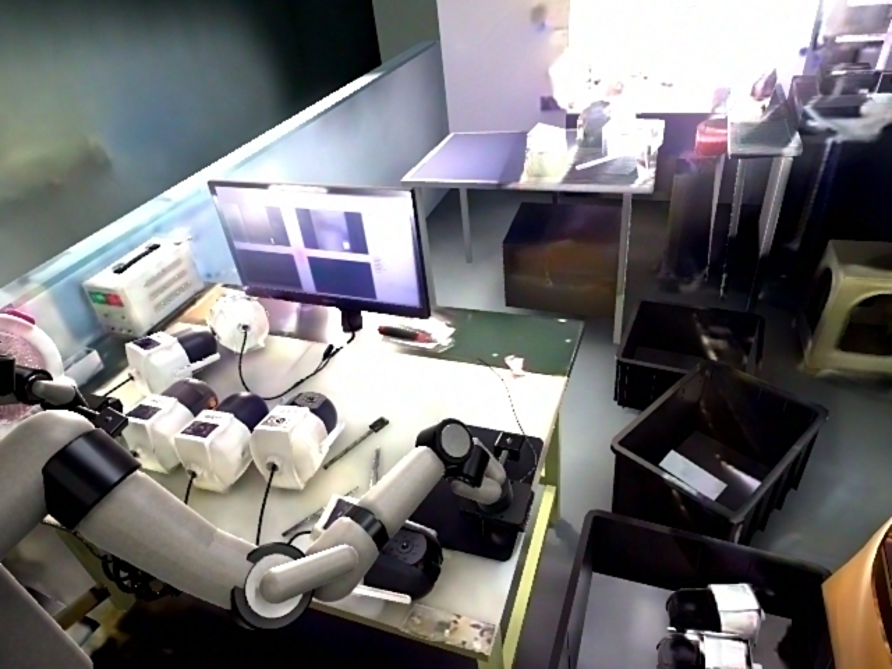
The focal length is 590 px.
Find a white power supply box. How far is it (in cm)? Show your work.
Location: (133, 294)
Edges: (100, 318), (193, 258)
Size in pixels = √((193 - 100)² + (318 - 258)²) = 111 px
Physical size ≈ 29.8 cm
Depth = focal length × physical size / size in pixels = 590 × 29.8 / 111 = 158.4 cm
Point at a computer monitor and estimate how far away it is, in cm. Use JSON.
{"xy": [378, 240], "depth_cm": 135.5}
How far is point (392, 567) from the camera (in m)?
0.870
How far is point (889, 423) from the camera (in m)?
2.066
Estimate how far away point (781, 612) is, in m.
1.471
